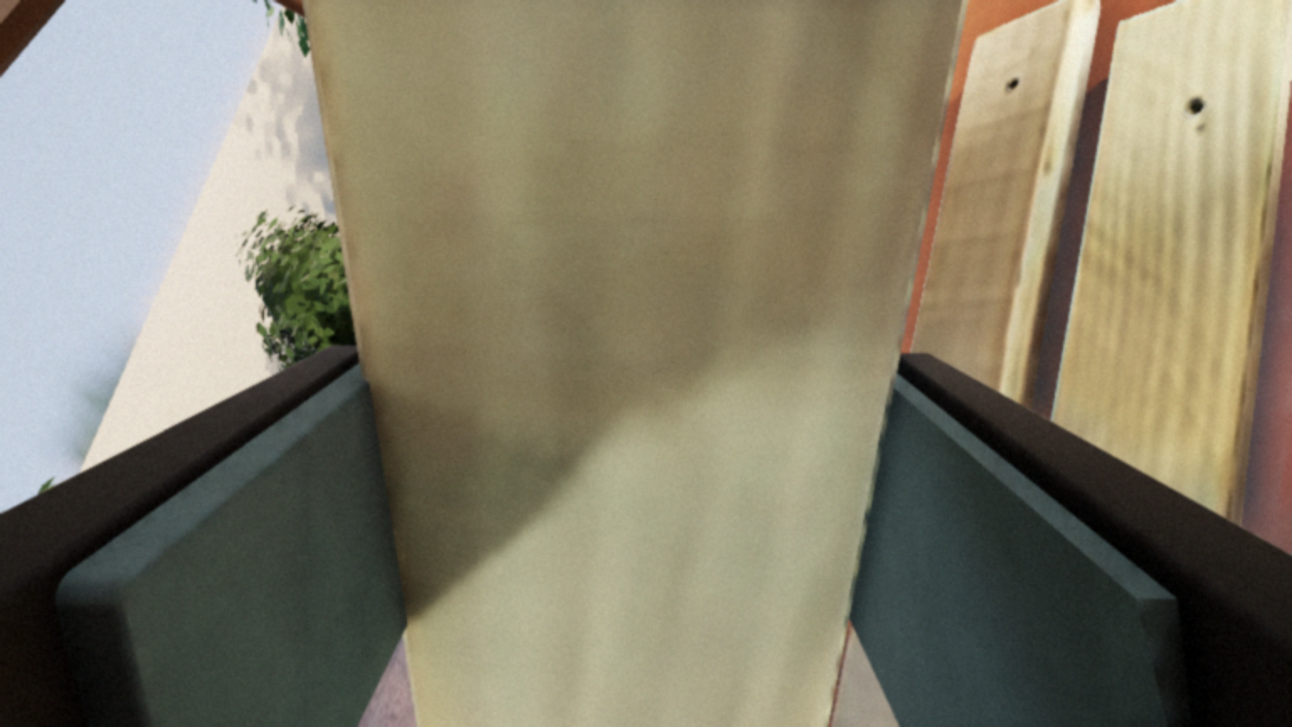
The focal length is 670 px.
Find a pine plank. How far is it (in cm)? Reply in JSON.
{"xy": [1008, 308], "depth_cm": 23.3}
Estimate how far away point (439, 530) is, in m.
0.066
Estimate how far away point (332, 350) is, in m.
0.066
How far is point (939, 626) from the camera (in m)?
0.052
